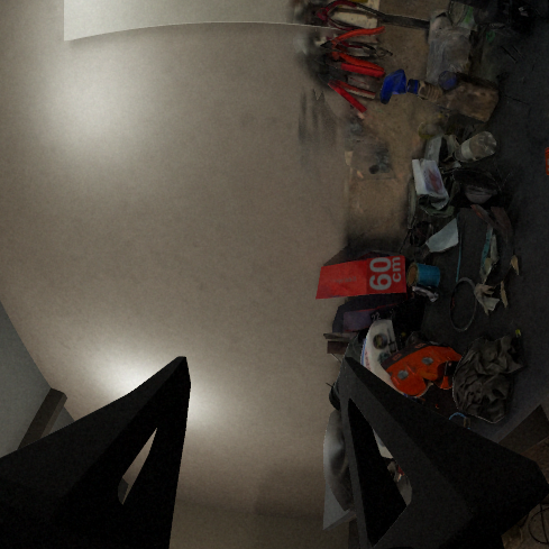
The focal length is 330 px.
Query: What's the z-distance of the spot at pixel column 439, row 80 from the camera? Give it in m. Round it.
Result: about 0.56 meters
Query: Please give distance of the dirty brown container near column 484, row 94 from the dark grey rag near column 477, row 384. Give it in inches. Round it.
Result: about 23 inches
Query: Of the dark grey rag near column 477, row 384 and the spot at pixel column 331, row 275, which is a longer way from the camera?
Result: the spot at pixel column 331, row 275
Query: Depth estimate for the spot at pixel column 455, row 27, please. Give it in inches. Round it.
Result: about 23 inches
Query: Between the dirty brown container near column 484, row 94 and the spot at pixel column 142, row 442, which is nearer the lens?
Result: the spot at pixel column 142, row 442
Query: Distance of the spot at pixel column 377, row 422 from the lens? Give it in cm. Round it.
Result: about 7 centimeters
